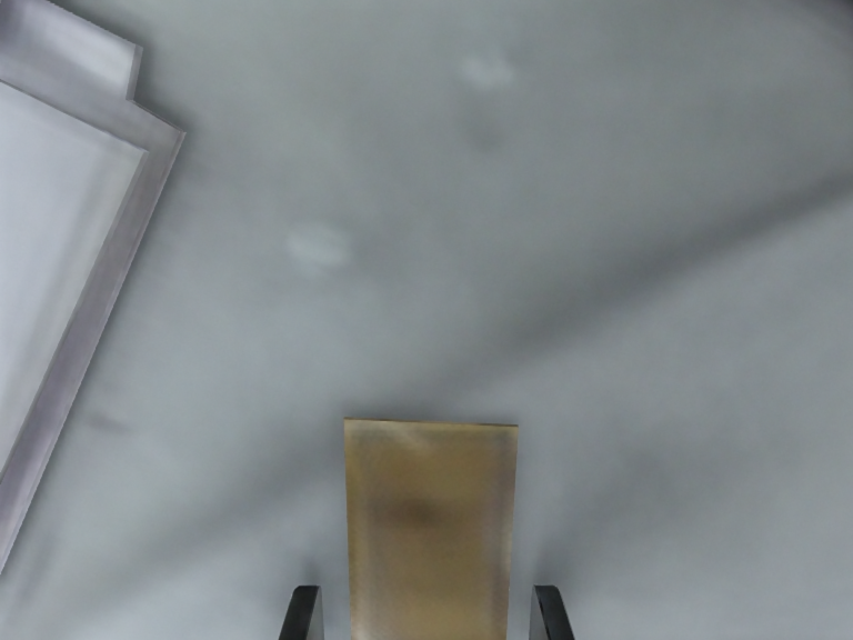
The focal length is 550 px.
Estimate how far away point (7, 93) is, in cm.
9.9
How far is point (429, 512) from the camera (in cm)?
12.8
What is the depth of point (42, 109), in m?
0.100
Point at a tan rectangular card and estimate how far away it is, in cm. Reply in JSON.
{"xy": [430, 546], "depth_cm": 13.1}
